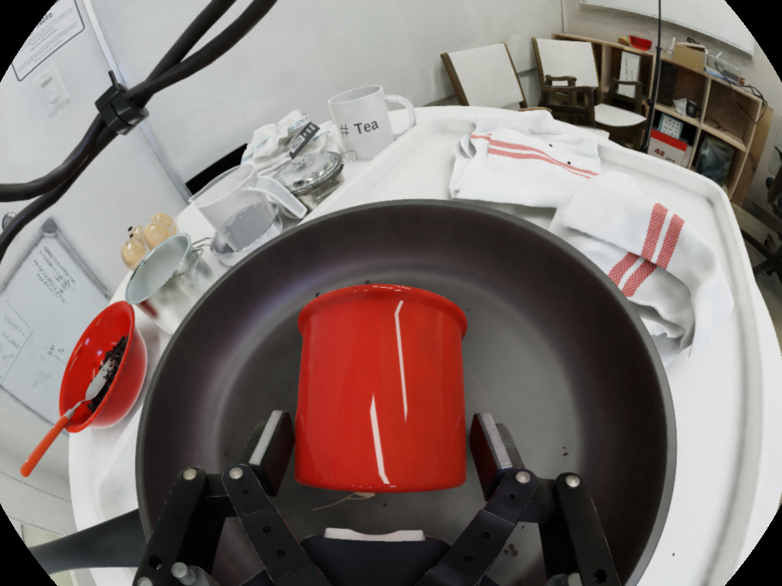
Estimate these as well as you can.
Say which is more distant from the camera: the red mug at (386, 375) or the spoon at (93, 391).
The spoon.

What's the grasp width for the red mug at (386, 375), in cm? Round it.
Roughly 7 cm.

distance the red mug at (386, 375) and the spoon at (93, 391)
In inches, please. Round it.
Roughly 14 in.

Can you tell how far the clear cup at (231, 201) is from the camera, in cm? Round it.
Roughly 27 cm.

